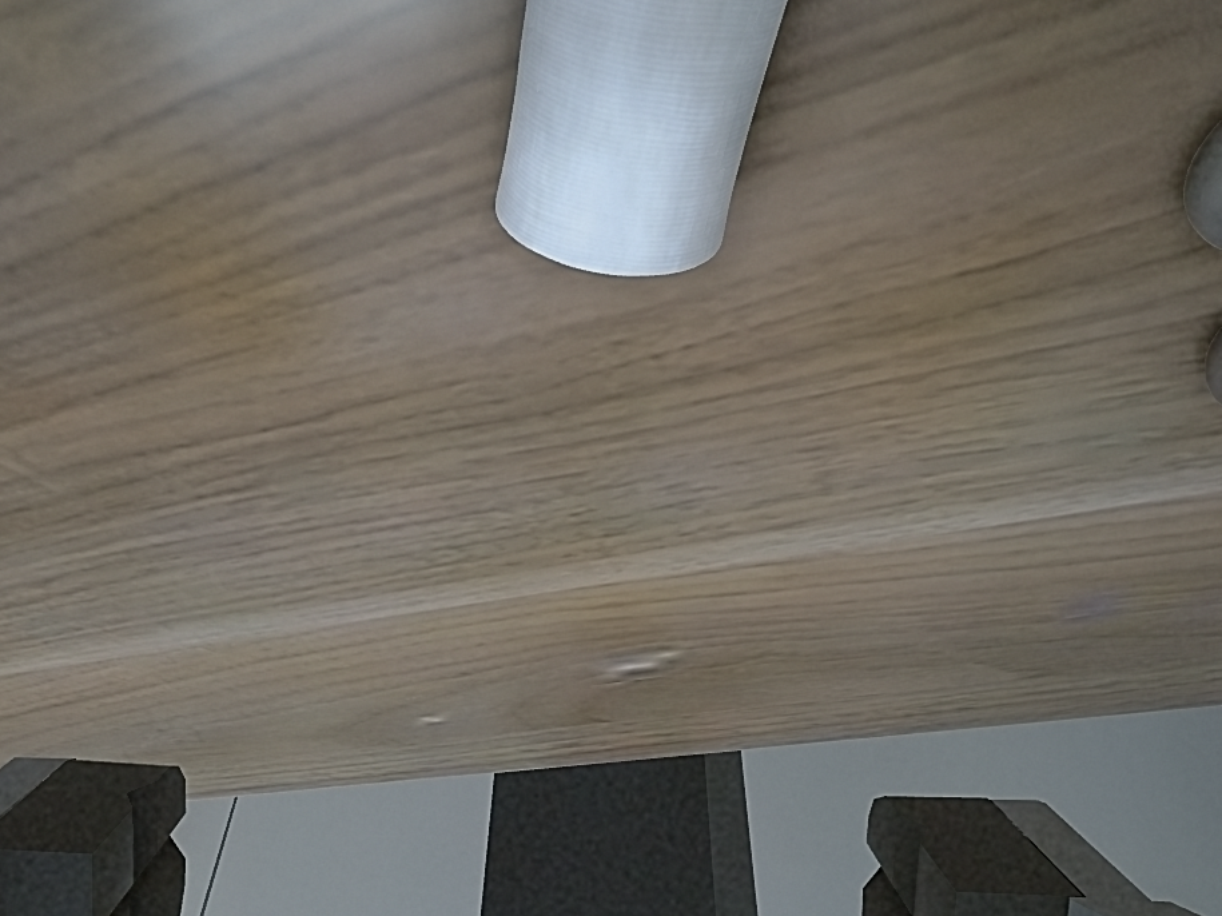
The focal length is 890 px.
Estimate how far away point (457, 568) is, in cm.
23.8
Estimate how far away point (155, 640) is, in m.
0.28
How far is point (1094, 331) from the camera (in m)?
0.17
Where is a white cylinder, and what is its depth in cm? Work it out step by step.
Position in the image: (601, 183)
Opposite edges: (522, 36), (764, 74)
Apparent size = sqrt((764 - 522)**2 + (74 - 36)**2) = 245 px
Real size ~ 3.3 cm
Depth = focal length * real size / apparent size = 890 * 3.3 / 245 = 12.0 cm
